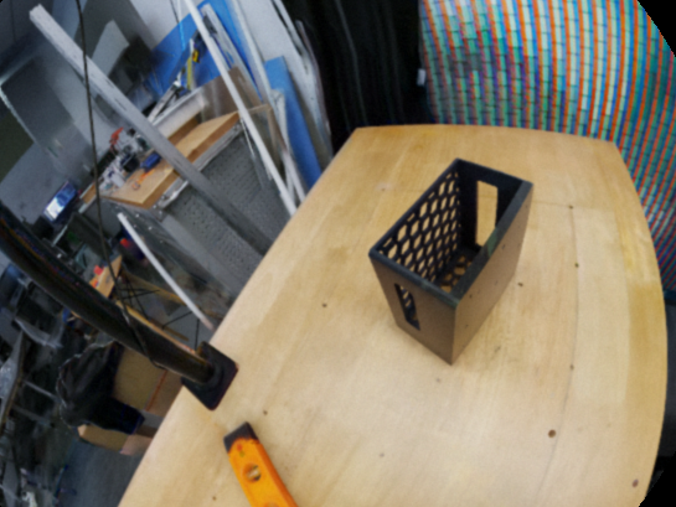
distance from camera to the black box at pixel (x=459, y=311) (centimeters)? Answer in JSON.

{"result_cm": 16.6}

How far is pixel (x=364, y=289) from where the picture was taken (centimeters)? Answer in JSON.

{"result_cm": 34.9}

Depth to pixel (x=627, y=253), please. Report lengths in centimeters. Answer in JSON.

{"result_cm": 22.7}

